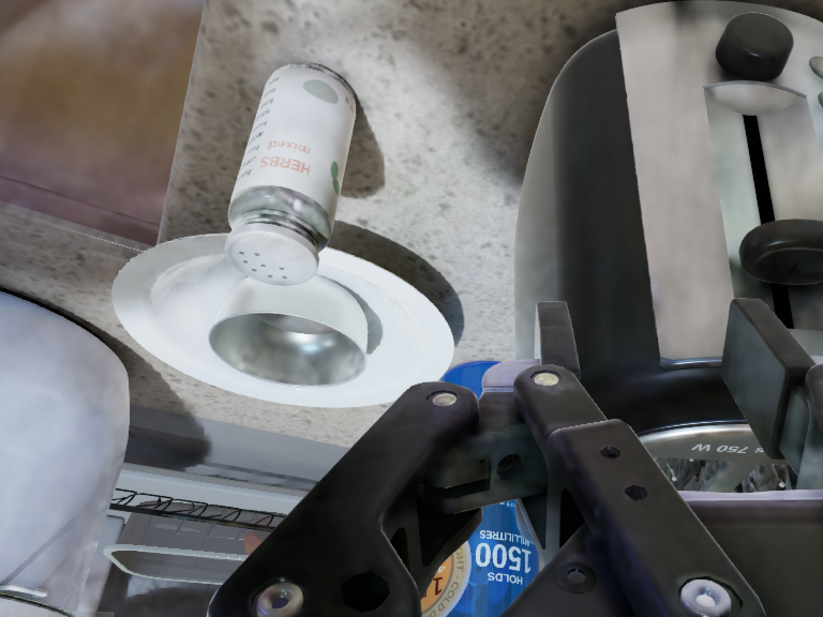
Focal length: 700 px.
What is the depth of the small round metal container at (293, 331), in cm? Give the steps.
Actual size: about 11.0 cm
Endpoints: (209, 331), (367, 331)
Apparent size = 367 - 209 = 158 px
Depth = focal length * actual size / apparent size = 700 * 11.0 / 158 = 48.7 cm
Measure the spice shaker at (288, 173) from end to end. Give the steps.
Actual size: about 11.0 cm
Endpoints: (267, 283), (311, 64)
Apparent size = sqrt((311 - 267)^2 + (283 - 64)^2) = 223 px
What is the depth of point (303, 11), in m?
0.322
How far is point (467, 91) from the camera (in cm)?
35.8
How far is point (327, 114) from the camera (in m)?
0.333
